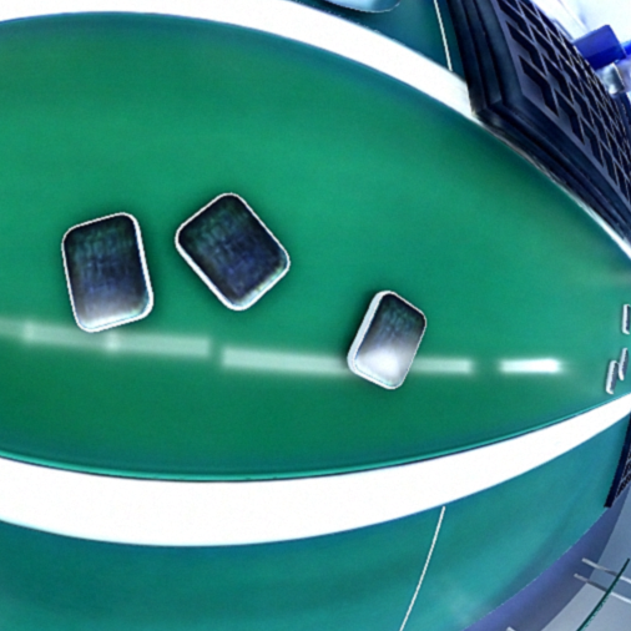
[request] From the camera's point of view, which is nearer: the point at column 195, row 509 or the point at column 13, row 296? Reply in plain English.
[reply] Looking at the point at column 195, row 509 and the point at column 13, row 296, what sits nearer the lens is the point at column 13, row 296.
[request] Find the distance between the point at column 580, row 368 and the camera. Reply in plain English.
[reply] The point at column 580, row 368 lies at roughly 29.5 centimeters from the camera.
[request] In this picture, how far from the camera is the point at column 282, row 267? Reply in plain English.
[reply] From where the picture was taken, the point at column 282, row 267 is about 14.7 centimeters away.
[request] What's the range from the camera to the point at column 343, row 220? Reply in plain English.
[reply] Seen from the camera, the point at column 343, row 220 lies at a depth of 17.0 centimeters.
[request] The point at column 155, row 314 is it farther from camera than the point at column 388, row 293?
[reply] no
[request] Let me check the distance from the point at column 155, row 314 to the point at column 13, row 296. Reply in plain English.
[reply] The distance from the point at column 155, row 314 to the point at column 13, row 296 is 7.6 centimeters.
